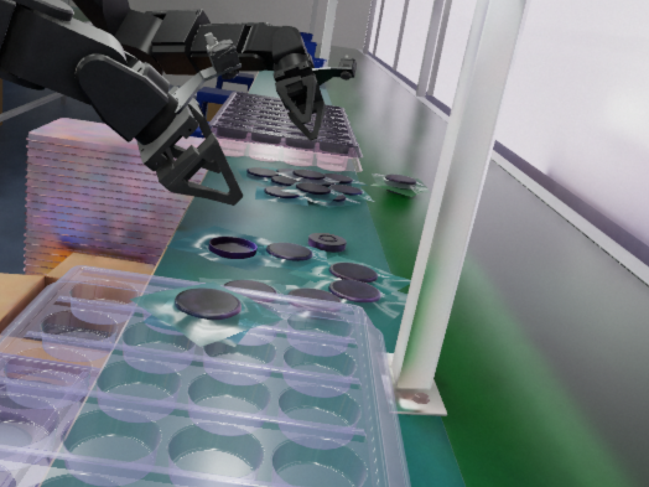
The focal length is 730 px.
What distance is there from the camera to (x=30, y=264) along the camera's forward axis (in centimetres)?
223.9

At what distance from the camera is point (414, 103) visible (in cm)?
302.0

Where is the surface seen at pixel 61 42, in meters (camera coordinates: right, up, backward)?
(-0.230, 0.176, -0.637)

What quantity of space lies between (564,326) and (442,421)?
33.0 centimetres

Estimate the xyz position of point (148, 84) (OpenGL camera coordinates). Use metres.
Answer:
(-0.162, 0.145, -0.668)

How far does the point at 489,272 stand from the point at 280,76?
48.0 cm

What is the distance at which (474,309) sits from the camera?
91.4 cm

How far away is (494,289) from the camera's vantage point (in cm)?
99.7

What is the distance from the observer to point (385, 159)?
1769mm

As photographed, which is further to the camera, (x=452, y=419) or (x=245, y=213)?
(x=245, y=213)

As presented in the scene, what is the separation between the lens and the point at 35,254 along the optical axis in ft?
7.319

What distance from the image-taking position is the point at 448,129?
2.088 ft

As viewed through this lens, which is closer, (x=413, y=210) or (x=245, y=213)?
(x=245, y=213)

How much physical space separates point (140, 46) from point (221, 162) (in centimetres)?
78.3

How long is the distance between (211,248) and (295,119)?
1.375 feet

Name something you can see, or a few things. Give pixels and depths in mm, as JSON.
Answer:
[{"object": "white post", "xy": [481, 100], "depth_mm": 600}, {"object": "black round lid", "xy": [187, 309], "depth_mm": 663}, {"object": "wrapped black disc", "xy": [343, 268], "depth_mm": 941}]

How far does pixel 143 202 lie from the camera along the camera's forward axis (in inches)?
85.70

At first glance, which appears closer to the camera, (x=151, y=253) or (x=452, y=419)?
(x=452, y=419)
